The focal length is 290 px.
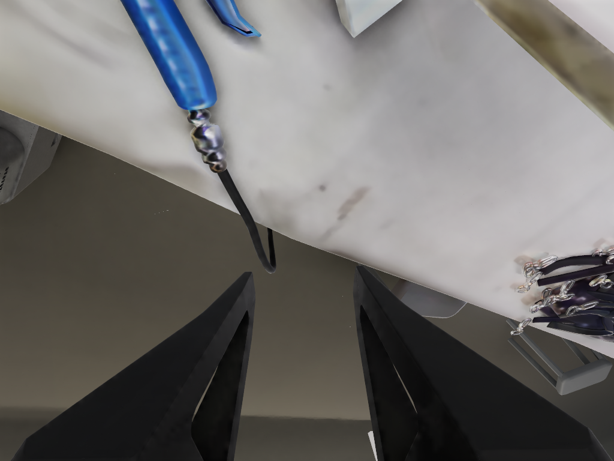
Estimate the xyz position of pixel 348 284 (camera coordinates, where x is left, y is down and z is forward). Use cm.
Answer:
(-21.8, 28.5, 155.3)

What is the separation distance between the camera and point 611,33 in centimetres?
6.8

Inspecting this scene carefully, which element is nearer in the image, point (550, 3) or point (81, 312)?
point (550, 3)

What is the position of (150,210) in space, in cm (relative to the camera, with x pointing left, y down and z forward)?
(58.1, -7.5, 109.0)

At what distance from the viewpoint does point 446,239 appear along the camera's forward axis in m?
0.379

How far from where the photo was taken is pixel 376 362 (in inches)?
3.72

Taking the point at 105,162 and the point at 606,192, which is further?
the point at 105,162

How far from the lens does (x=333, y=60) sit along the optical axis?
0.754ft

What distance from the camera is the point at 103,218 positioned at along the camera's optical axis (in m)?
1.077

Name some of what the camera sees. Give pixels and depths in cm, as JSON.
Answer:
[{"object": "blue air gun", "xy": [185, 65], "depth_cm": 19.2}, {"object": "black air hose", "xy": [254, 235], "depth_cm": 30.5}]

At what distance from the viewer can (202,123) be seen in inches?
8.78

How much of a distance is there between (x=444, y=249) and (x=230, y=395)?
364 mm

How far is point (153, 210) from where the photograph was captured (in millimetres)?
1092

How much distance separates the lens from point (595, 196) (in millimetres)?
378

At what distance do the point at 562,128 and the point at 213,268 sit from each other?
1.256 m

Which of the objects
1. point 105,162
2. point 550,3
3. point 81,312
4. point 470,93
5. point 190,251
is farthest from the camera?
point 81,312

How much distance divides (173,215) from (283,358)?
1222 mm

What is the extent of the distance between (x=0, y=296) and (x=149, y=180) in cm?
85.7
